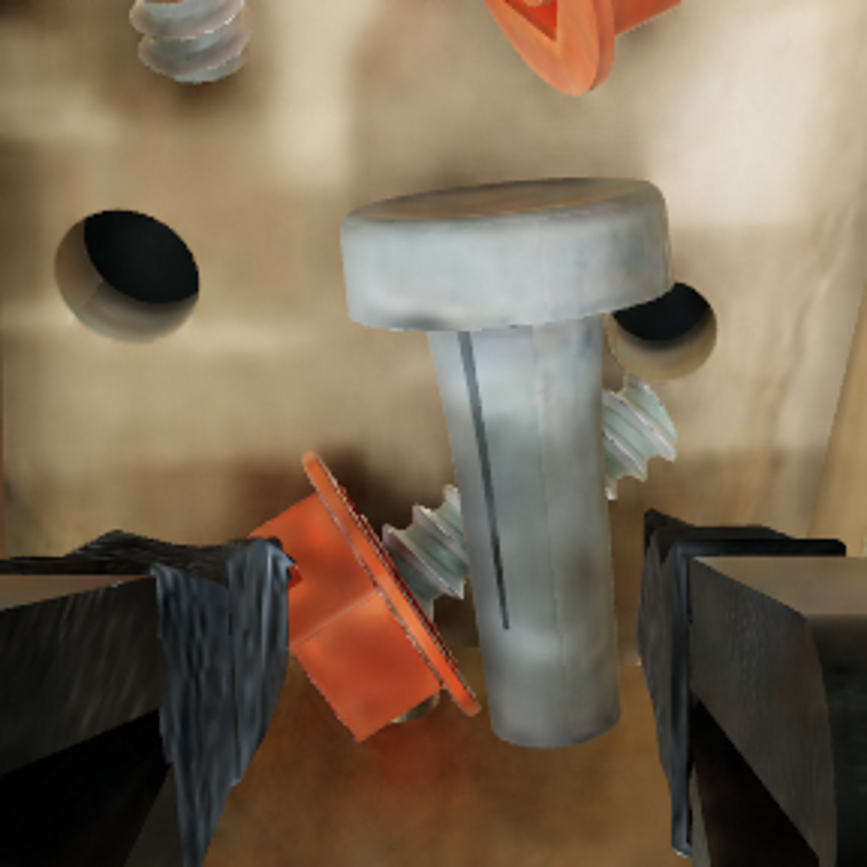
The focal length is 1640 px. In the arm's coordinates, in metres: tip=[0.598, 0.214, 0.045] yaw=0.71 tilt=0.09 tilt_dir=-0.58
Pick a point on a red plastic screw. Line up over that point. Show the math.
Red plastic screw: at (341, 648)
Where the gripper would land: (483, 486)
Gap right in the picture ~ -0.015 m
Gap up in the picture ~ -0.017 m
Picture right, in the arm's axes = (cos(yaw), sin(yaw)) = (cos(0.71), sin(0.71)) = (0.758, 0.652)
Picture up, in the arm's axes = (-sin(yaw), cos(yaw)) = (-0.652, 0.758)
Move = gap right * picture right + gap up * picture up = -0.015 * (0.758, 0.652) + (-0.017) * (-0.652, 0.758) = (0.000, -0.023) m
Goal = tip + move = (0.598, 0.214) + (0.000, -0.023) = (0.598, 0.191) m
Distance to move = sqrt(0.000**2 + (-0.023)**2) = 0.023 m
Lined up before moving (within 0.02 m)? 0.023 >= 0.02, so no
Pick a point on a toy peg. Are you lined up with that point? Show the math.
Toy peg: at (546, 651)
Where the gripper would land: (483, 486)
Gap right in the picture ~ 0.006 m
Gap up in the picture ~ -0.017 m
Picture right, in the arm's axes = (cos(yaw), sin(yaw)) = (cos(0.71), sin(0.71)) = (0.758, 0.652)
Picture up, in the arm's axes = (-sin(yaw), cos(yaw)) = (-0.652, 0.758)
Move = gap right * picture right + gap up * picture up = 0.006 * (0.758, 0.652) + (-0.017) * (-0.652, 0.758) = (0.016, -0.009) m
Goal = tip + move = (0.598, 0.214) + (0.016, -0.009) = (0.614, 0.205) m
Distance to move = sqrt(0.016**2 + (-0.009)**2) = 0.018 m
Lined up (within 0.02 m)? 0.018 < 0.02, so yes
